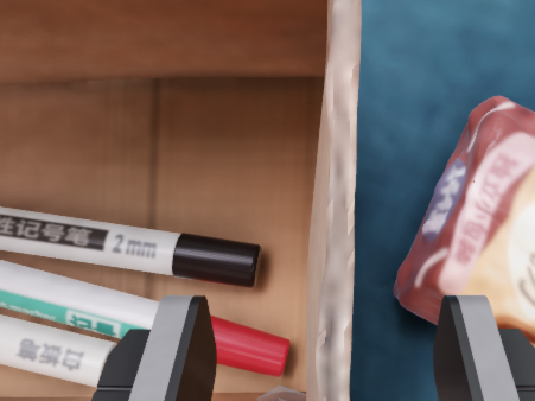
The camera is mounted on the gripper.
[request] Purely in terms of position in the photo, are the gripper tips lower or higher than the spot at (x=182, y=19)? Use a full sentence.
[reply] In the photo, the gripper tips appear lower than the spot at (x=182, y=19).
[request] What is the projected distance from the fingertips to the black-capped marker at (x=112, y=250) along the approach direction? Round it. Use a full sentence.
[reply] For the fingertips to be even with the black-capped marker at (x=112, y=250), the arm must advance 9 centimetres.
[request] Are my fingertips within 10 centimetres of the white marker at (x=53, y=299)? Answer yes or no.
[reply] no
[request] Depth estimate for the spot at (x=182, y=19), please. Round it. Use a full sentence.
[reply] The distance between the lens and the spot at (x=182, y=19) is 13 centimetres.
